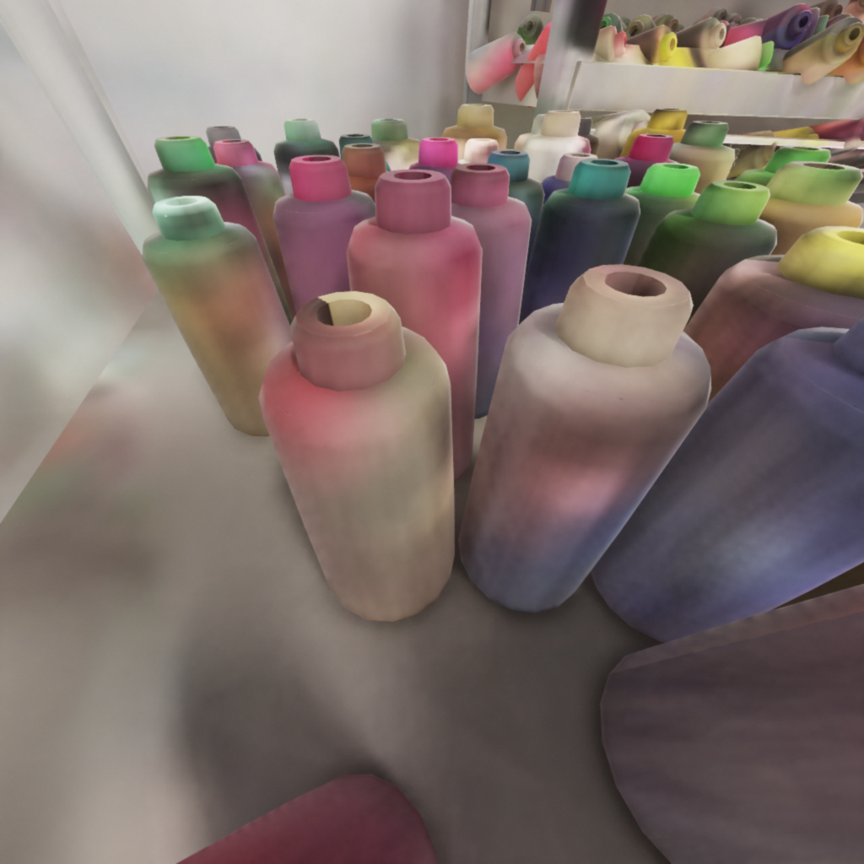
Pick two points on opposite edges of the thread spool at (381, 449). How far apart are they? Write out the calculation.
True span ≈ 4.6 cm
Opposite edges: (288, 485), (452, 422)
Apparent span = √((452 − 288)² + (485 − 422)²) = 176 px
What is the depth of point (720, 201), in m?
0.147
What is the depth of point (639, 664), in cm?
11.2
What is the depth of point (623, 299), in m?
0.066
